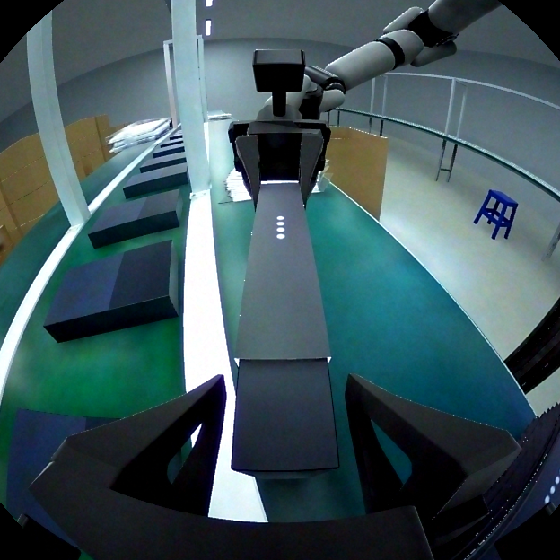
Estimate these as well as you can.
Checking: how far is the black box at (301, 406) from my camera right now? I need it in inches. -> Approximately 2.9 inches.
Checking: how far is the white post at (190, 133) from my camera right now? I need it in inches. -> Approximately 15.6 inches.
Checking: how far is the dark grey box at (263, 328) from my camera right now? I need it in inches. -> Approximately 3.7 inches.
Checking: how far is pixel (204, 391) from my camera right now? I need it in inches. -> Approximately 3.0 inches.
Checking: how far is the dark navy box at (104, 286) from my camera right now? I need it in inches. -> Approximately 9.1 inches.
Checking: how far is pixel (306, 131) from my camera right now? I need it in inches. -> Approximately 7.9 inches.
